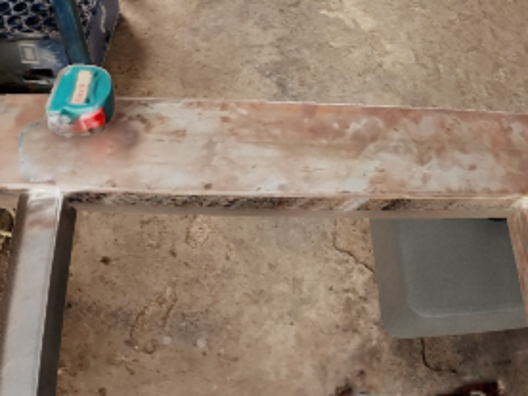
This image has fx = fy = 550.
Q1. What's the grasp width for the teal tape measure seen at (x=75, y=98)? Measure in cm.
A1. 6.1 centimeters

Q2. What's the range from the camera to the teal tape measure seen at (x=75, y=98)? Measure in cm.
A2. 46.1 centimeters

